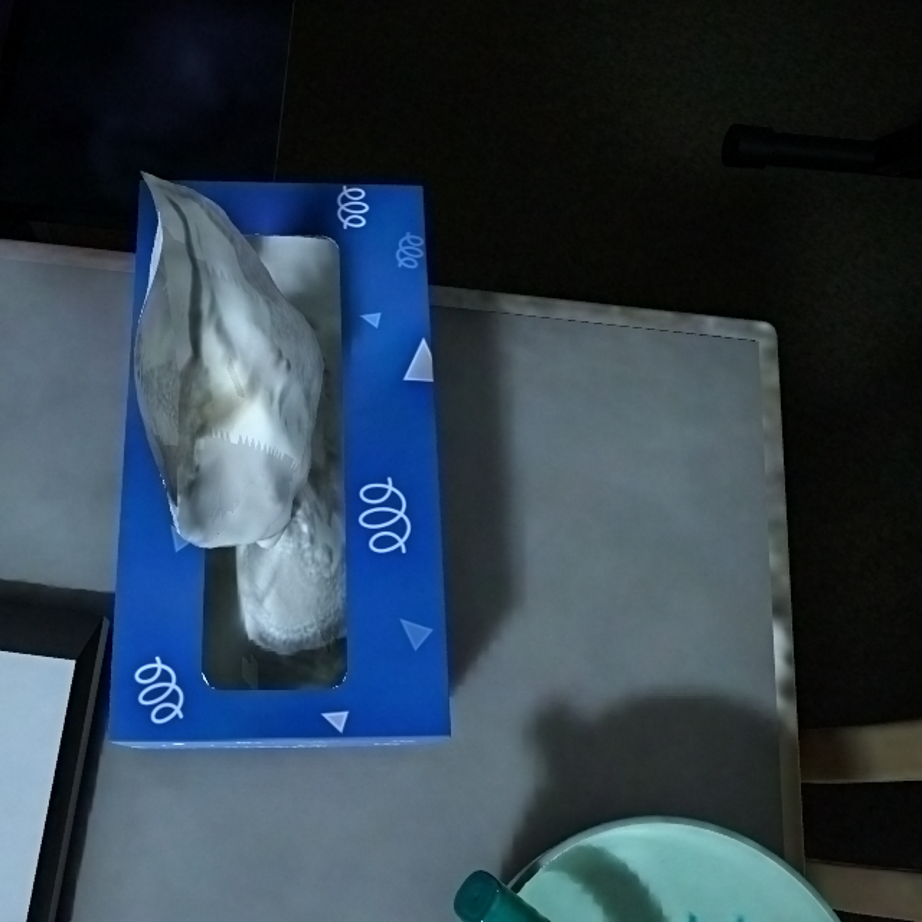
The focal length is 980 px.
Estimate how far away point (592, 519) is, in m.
0.470
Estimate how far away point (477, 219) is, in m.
1.388
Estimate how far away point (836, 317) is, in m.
1.372
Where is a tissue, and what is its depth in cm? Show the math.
Pixel: (208, 333)
Edge pixels: (222, 547), (233, 224)
Span in the image = √((233 − 222)² + (547 − 224)²) = 323 px
Actual span ≈ 10.6 cm
Depth = focal length × actual span ÷ span in the image = 980 × 10.6 ÷ 323 = 32.2 cm
